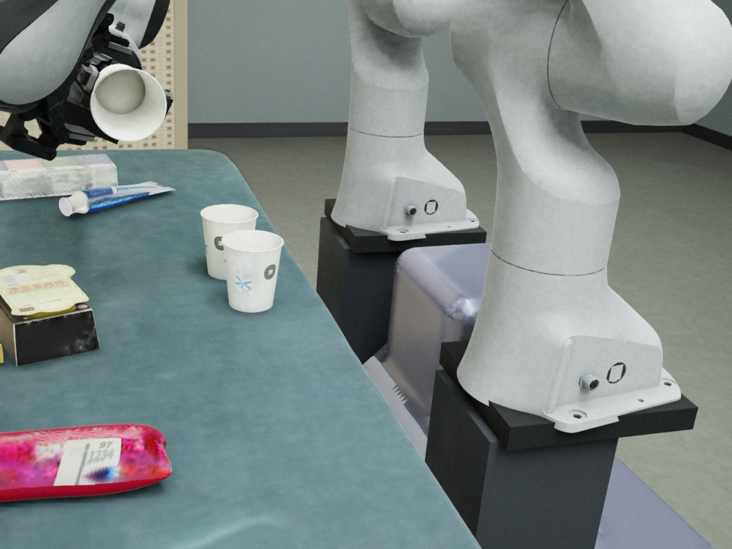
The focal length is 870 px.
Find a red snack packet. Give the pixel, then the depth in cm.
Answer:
(29, 460), 67.2 cm

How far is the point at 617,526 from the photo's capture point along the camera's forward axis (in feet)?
4.196

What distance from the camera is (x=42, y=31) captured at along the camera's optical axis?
1.765ft

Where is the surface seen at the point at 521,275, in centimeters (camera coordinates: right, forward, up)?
(14.1, 79.4, -0.1)

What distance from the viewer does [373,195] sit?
1.247 meters

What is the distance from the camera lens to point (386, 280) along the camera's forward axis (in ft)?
4.235

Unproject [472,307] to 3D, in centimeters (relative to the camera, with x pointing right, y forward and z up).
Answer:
(12.7, 104.0, -3.9)

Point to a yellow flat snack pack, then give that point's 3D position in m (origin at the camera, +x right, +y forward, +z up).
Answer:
[59, 296], at (-0.310, 0.886, -0.022)

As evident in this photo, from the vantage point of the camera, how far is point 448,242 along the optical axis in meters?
1.279

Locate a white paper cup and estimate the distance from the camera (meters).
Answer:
(114, 107), 0.919 meters

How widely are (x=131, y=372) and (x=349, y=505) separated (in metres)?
0.295

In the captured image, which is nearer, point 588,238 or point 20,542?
point 20,542

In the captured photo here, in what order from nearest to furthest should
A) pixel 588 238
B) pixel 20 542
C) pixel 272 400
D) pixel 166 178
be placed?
pixel 20 542, pixel 588 238, pixel 272 400, pixel 166 178

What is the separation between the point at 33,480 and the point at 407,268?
1.971 feet

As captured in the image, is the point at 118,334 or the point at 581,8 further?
the point at 118,334

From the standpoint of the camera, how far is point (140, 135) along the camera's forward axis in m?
0.871

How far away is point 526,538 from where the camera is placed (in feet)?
2.873

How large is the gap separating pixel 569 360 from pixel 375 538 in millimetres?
255

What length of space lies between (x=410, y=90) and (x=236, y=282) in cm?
38.9

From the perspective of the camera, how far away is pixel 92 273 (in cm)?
109.8
